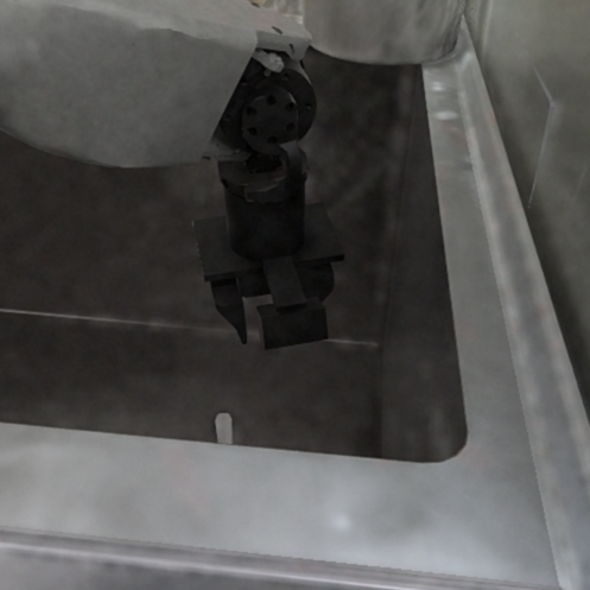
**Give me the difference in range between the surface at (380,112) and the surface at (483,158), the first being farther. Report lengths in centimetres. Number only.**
23.7

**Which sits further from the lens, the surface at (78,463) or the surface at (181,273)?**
surface at (181,273)

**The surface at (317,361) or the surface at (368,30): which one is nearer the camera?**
surface at (368,30)

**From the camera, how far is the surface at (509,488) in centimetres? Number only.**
26.6

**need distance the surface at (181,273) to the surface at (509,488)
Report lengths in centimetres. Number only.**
63.3

